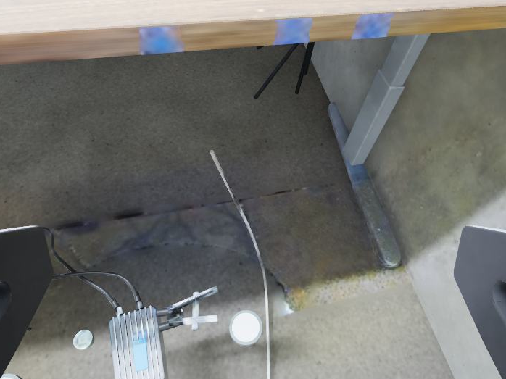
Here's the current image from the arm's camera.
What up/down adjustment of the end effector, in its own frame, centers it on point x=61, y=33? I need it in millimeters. Up: 55 mm
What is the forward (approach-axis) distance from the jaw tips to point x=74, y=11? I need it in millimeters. 200 mm
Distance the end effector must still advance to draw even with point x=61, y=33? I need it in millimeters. 184 mm
